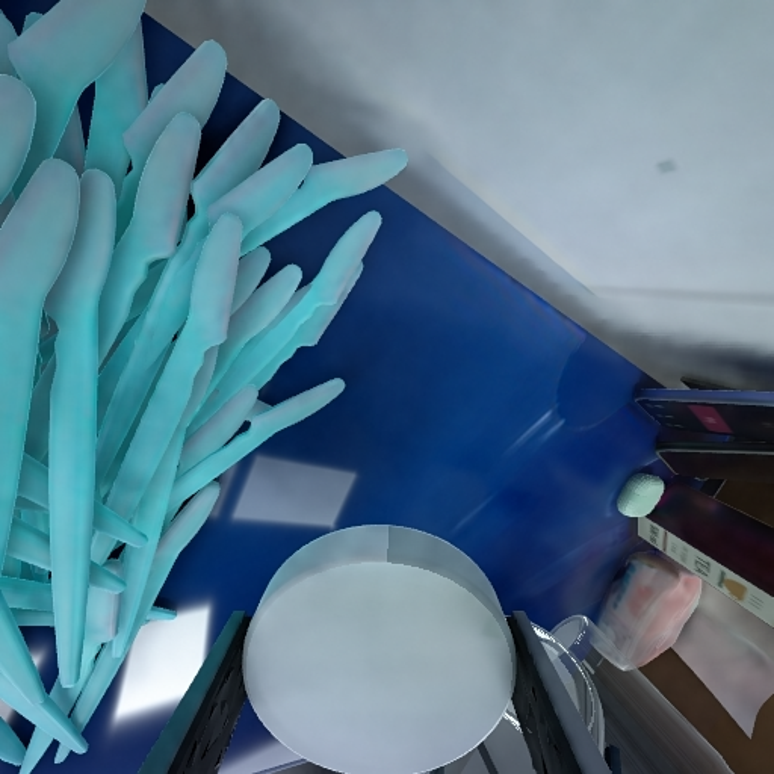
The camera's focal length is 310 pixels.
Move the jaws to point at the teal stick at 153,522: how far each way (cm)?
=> Left 9.1 cm; up 2.6 cm
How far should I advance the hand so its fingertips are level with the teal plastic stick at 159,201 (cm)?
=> 1.8 cm
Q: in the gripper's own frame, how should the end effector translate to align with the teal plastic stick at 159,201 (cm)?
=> Left 6.6 cm; up 13.9 cm
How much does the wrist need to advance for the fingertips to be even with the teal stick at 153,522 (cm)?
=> 2.7 cm
